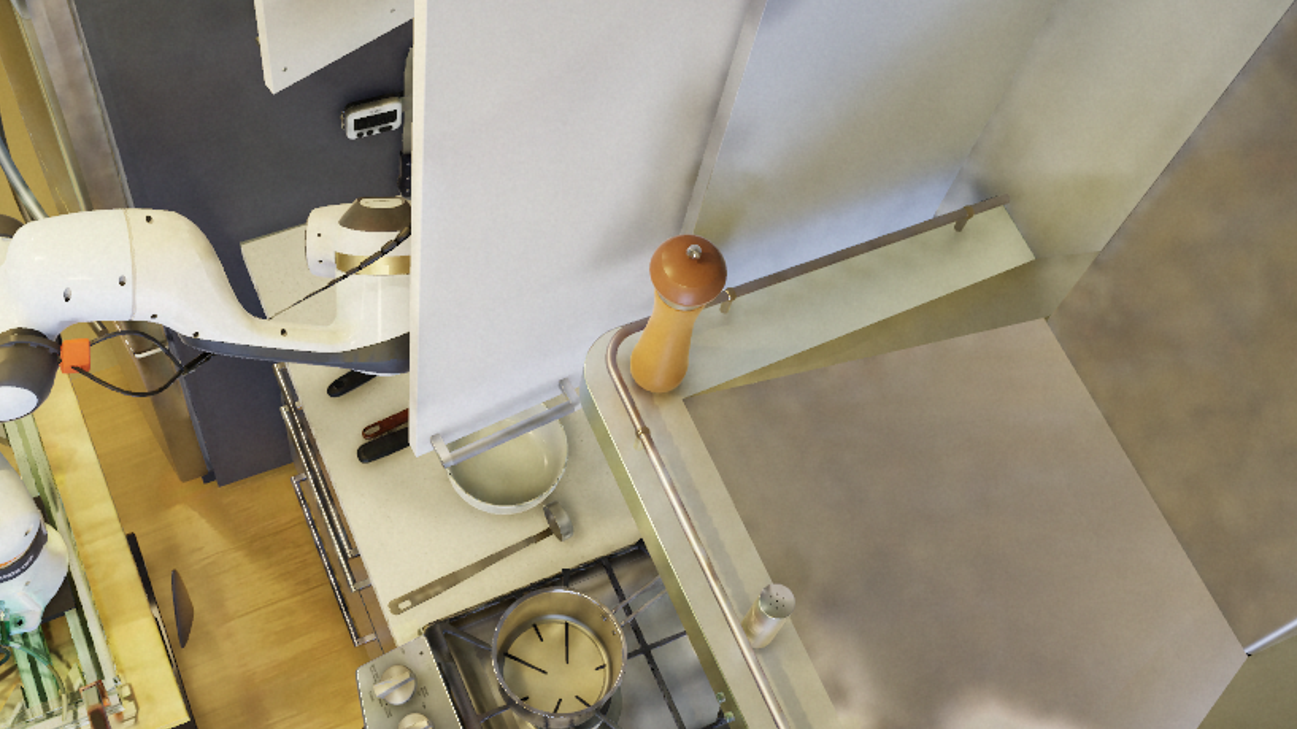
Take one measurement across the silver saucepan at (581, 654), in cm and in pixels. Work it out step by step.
True size ≈ 16.6 cm
Edge pixels: (575, 589), (588, 718)
Size in pixels = √((588 - 575)² + (718 - 589)²) = 130 px
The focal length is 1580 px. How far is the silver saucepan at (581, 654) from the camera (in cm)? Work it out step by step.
Distance from the camera = focal length × true size / size in pixels = 1580 × 16.6 / 130 = 201.8 cm
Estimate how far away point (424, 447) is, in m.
1.726
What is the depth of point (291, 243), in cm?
240.5
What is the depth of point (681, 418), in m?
1.456
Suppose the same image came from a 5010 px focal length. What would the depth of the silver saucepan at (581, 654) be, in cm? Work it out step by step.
Distance from the camera = focal length × true size / size in pixels = 5010 × 16.6 / 130 = 639.7 cm
